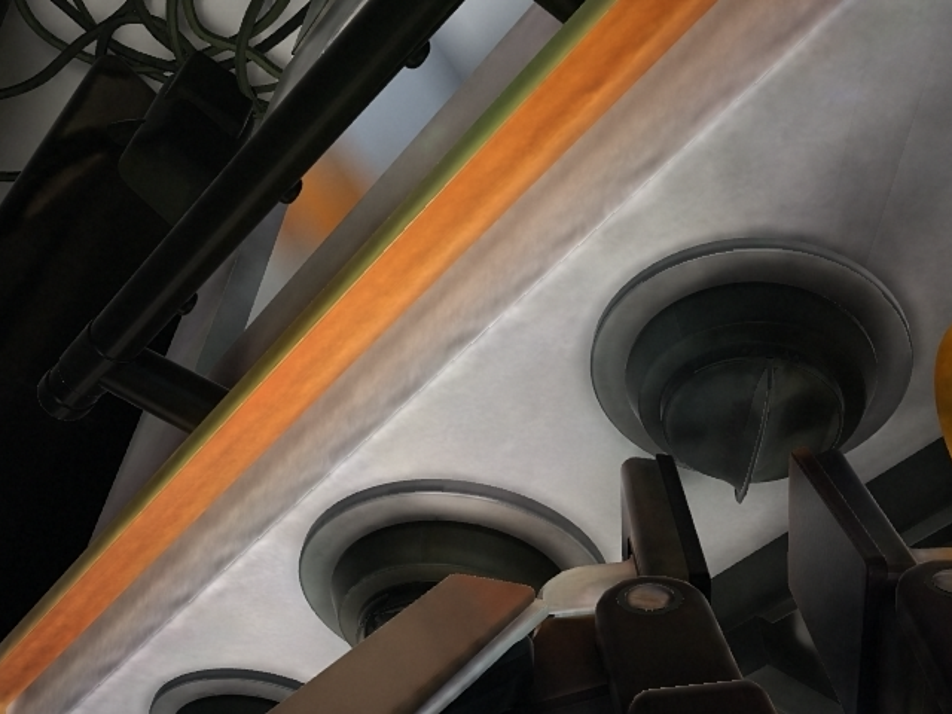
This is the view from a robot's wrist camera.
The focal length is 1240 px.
The side offset from the fingertips to the stove knob at <790, 347> works out to 0.010 m right.
For the fingers to line up with the spot at pixel <174, 433>, the hand should shift 0.131 m left.
The spot at pixel <159, 473> sits 0.139 m from the gripper's fingertips.
The approach-axis offset between the TCP and the stove knob at <790, 347> is 0.012 m.
The spot at pixel <174, 433> has a depth from the camera of 0.377 m.
